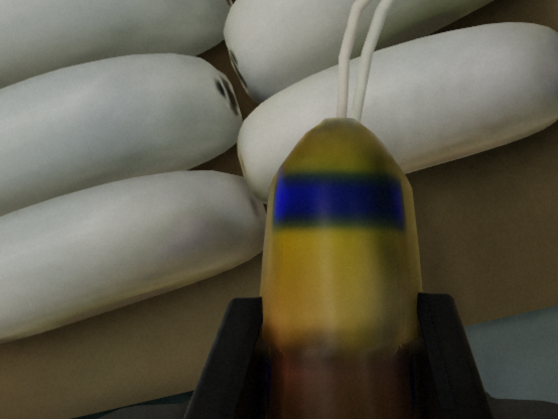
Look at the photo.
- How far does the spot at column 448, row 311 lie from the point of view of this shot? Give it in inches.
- About 3 inches.
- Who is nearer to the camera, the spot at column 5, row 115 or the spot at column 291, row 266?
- It's the spot at column 291, row 266.
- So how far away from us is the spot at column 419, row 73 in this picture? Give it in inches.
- Looks like 5 inches.
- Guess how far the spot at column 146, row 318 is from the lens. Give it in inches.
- It's about 7 inches away.
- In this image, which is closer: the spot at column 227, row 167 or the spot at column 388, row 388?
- The spot at column 388, row 388 is closer.
